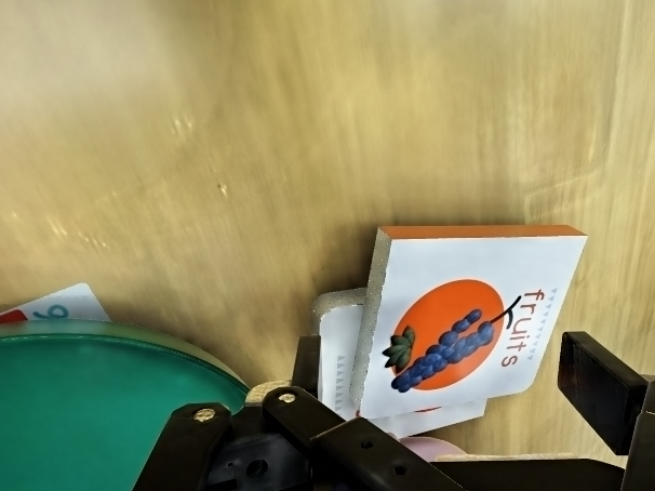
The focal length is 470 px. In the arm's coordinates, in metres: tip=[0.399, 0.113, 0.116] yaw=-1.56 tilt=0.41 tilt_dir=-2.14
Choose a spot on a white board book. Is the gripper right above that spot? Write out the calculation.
White board book: pixel (457, 303)
Where the gripper would land: (402, 305)
Offset right in the picture ≈ 0.026 m
Offset up in the picture ≈ -0.005 m
Picture right, in the arm's axes = (cos(yaw), sin(yaw)) = (cos(-1.56), sin(-1.56)) = (0.011, -1.000)
Picture up, in the arm's axes = (-sin(yaw), cos(yaw)) = (1.000, 0.011)
Move = offset right · picture right + offset up · picture up = 0.026 · (0.011, -1.000) + (-0.005) · (1.000, 0.011) = (-0.005, -0.026) m
Target = tip + move = (0.399, 0.113) + (-0.005, -0.026) = (0.394, 0.087) m
Length of the move = √((-0.005)² + (-0.026)²) = 0.026 m
Lined up (within 0.02 m)? 0.026 ≥ 0.02, so no
